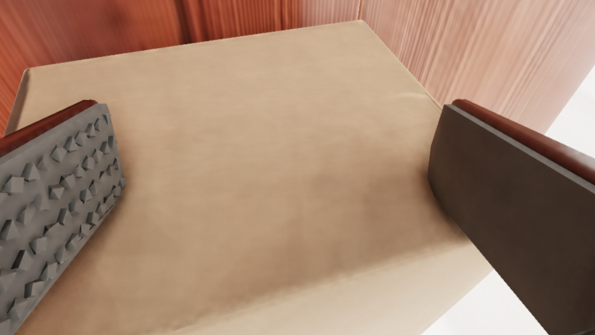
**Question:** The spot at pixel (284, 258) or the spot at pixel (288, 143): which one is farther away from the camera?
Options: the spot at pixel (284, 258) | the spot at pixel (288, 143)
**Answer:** the spot at pixel (288, 143)

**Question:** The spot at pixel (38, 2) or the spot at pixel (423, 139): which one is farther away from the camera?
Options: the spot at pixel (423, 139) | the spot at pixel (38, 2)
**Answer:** the spot at pixel (38, 2)

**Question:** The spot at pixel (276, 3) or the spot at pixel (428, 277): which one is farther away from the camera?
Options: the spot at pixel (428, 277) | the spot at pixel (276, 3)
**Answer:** the spot at pixel (276, 3)

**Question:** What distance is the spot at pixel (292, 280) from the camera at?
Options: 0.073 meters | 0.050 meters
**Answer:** 0.073 meters

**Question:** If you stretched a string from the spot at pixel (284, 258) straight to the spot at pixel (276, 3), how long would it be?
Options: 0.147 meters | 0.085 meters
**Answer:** 0.147 meters

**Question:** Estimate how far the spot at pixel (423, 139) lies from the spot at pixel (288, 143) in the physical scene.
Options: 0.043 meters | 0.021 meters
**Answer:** 0.043 meters

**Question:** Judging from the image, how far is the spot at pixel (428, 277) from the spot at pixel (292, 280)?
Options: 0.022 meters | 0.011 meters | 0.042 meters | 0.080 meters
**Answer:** 0.042 meters

